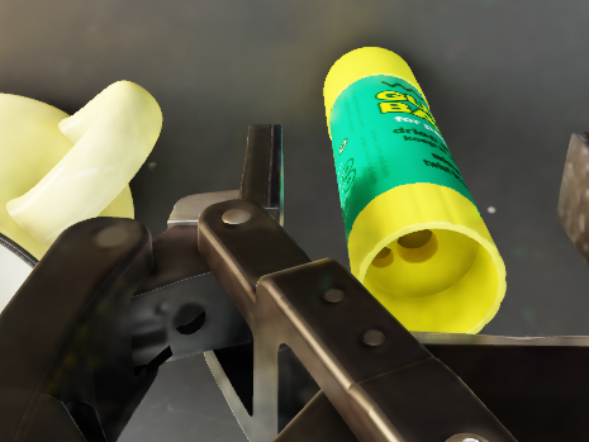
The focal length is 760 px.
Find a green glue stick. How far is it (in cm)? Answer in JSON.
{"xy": [399, 188], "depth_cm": 15.7}
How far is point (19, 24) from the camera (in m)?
0.24
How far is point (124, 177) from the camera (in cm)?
18.8
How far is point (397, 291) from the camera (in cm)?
16.8
